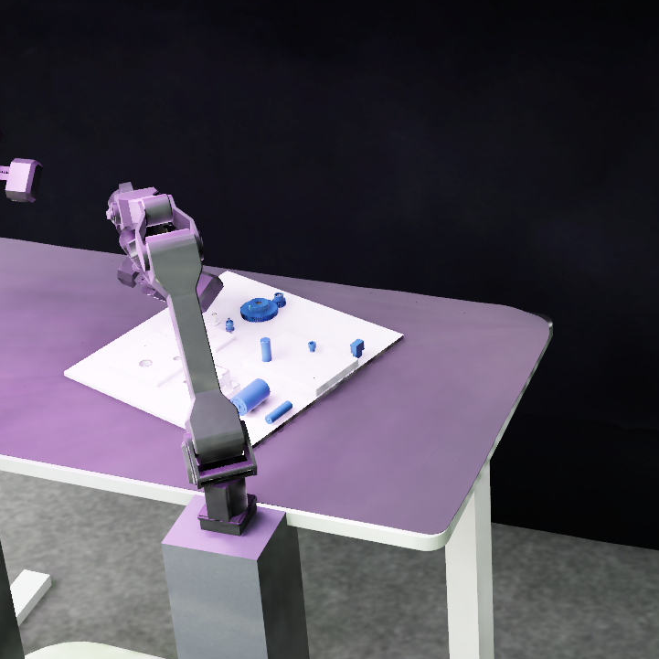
The camera sees the spot at (292, 649) at a depth of 2.4 m.
Relative to the camera, the spot at (95, 532) sits at a depth of 3.7 m.
Looking through the camera, the spot at (550, 657) is about 3.3 m away.
Relative to the camera, the spot at (43, 641) sits at a depth of 3.4 m.
The distance between the lens and the spot at (333, 463) is 2.4 m.
Of the spot at (313, 331) and the spot at (534, 603), the one with the larger depth is the spot at (534, 603).
